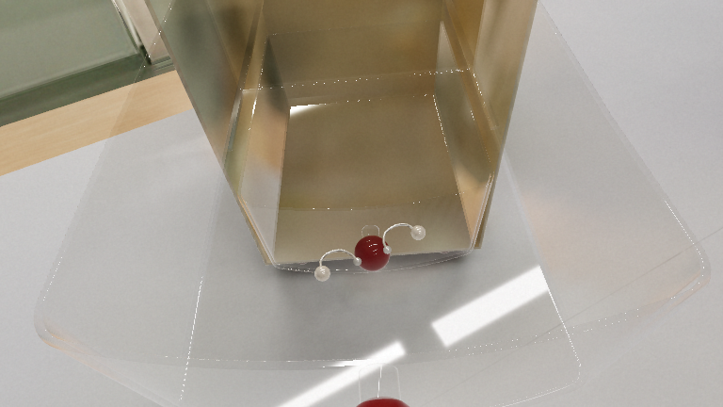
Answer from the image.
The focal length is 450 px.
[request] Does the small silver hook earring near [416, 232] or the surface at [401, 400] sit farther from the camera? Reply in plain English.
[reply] In terms of distance to the camera, between the small silver hook earring near [416, 232] and the surface at [401, 400] the larger belongs to the small silver hook earring near [416, 232].
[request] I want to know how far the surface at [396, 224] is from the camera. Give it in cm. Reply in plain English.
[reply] The surface at [396, 224] is at a depth of 15.5 cm.
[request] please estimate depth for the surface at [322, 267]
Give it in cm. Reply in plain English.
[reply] Measured from the camera, the surface at [322, 267] is 14.2 cm away.
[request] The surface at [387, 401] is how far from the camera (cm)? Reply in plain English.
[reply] The surface at [387, 401] lies at roughly 8.6 cm from the camera.
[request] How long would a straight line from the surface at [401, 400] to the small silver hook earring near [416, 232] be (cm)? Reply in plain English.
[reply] The Euclidean distance from the surface at [401, 400] to the small silver hook earring near [416, 232] measures 6.7 cm.
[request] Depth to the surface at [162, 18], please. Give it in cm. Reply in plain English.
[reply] The photo places the surface at [162, 18] at a depth of 14.8 cm.
